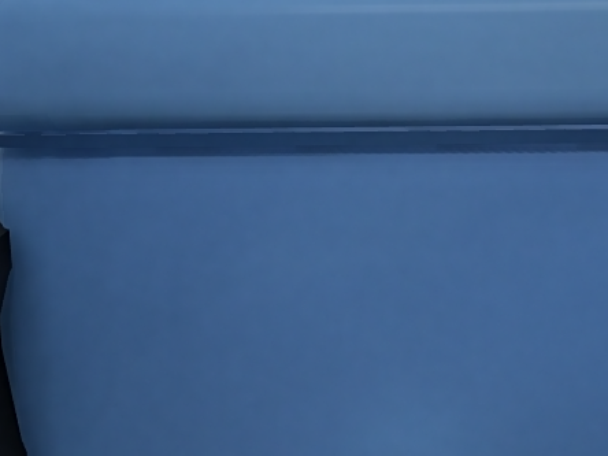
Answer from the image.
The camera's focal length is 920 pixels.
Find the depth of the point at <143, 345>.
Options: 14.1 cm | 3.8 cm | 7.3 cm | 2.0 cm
7.3 cm
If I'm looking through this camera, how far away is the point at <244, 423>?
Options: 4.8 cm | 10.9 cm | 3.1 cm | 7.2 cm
7.2 cm
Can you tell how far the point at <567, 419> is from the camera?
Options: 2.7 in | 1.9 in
2.7 in
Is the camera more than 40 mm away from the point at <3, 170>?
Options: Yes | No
Yes
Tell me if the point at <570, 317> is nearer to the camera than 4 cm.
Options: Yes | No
No
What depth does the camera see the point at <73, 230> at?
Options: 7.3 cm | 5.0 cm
7.3 cm
